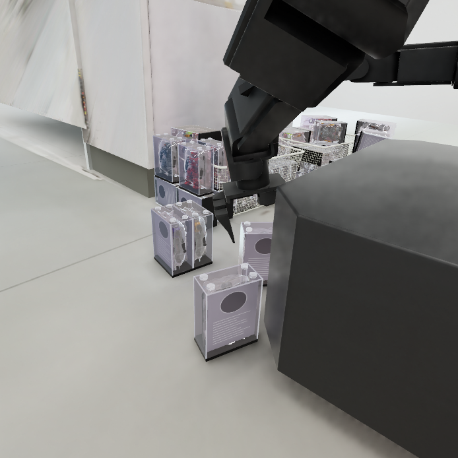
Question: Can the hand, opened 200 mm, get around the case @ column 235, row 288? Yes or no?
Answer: yes

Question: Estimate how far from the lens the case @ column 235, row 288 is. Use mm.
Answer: 430

